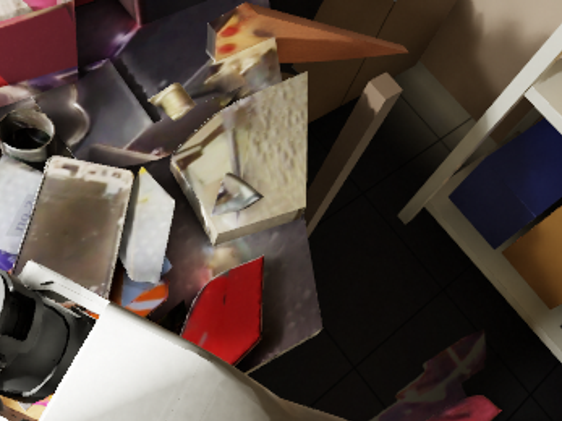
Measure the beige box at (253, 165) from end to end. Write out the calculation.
Real span ≈ 15.6 cm
Edges: (184, 194), (307, 143)
Span in the image = √((307 − 184)² + (194 − 143)²) = 133 px
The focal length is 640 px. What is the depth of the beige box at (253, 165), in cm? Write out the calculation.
Depth = focal length × real span ÷ span in the image = 640 × 15.6 ÷ 133 = 75.1 cm
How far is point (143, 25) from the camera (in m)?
0.801
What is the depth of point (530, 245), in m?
1.407
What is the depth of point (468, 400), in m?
1.394
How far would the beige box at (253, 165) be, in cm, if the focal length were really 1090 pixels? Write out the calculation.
Depth = focal length × real span ÷ span in the image = 1090 × 15.6 ÷ 133 = 127.8 cm
